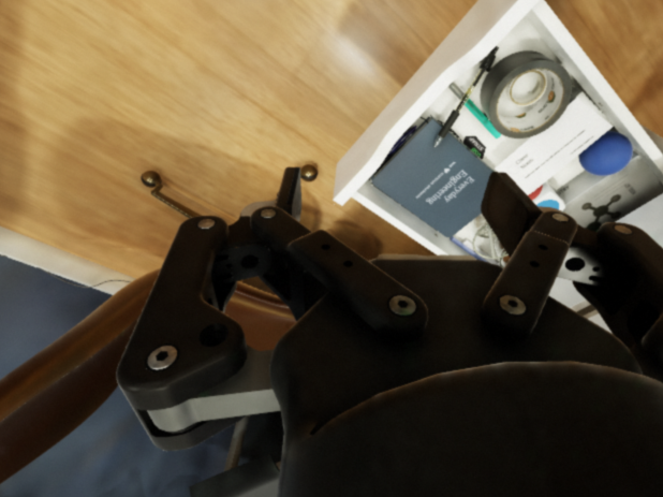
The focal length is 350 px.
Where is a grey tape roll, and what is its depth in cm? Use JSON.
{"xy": [548, 115], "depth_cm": 45.1}
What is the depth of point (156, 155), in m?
1.101
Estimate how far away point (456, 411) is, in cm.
4.0
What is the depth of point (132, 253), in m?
1.381
